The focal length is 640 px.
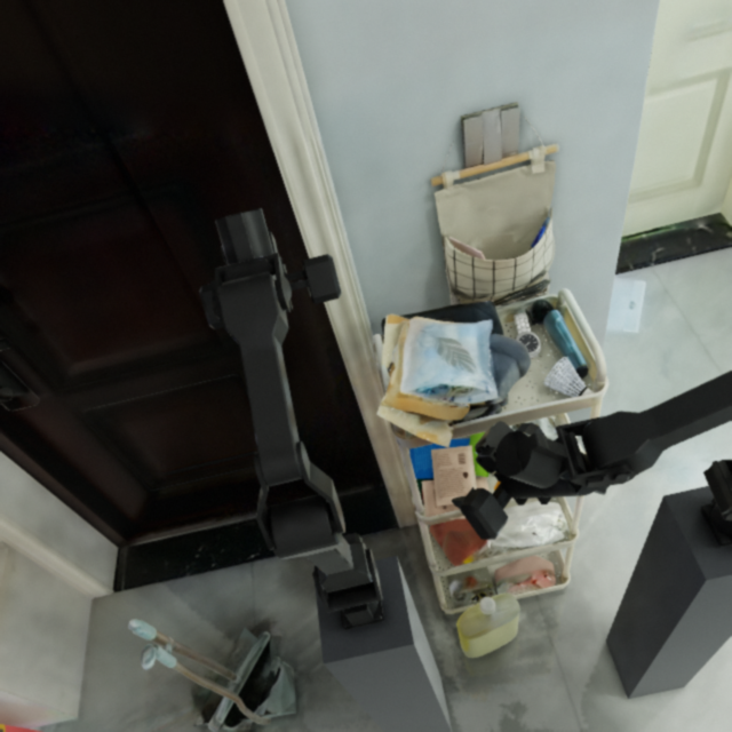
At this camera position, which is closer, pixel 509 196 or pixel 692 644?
pixel 509 196

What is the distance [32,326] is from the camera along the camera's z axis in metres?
1.313

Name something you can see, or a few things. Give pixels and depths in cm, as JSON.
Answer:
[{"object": "white shuttlecock", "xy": [572, 375], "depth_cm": 108.2}, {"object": "checked hanging organizer", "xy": [466, 211], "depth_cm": 107.8}, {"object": "yellow bottle", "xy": [472, 641], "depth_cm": 156.2}, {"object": "dustpan", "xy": [277, 683], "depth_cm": 164.8}, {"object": "light blue packet", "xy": [452, 373], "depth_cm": 100.7}, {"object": "pale pink packet", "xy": [454, 477], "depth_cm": 130.8}]

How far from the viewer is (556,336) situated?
1.115 meters

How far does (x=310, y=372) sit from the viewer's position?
1555 mm

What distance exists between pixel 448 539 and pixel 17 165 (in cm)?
118.1

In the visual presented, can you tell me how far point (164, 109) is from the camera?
1.011m

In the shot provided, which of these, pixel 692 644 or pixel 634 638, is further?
pixel 634 638

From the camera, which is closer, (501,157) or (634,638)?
(501,157)

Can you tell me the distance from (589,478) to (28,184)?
98.9 cm

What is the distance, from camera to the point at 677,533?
1008 millimetres

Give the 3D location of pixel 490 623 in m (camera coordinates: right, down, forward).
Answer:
(0.296, 0.615, 1.527)

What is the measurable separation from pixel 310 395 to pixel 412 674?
0.733 metres

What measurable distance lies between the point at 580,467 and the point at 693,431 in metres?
0.130

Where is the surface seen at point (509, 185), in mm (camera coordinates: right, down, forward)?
(235, -295, 1050)

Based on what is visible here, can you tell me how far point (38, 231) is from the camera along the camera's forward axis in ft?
3.750

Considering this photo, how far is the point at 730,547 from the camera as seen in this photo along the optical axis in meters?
0.963

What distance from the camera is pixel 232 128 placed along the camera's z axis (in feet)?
3.454
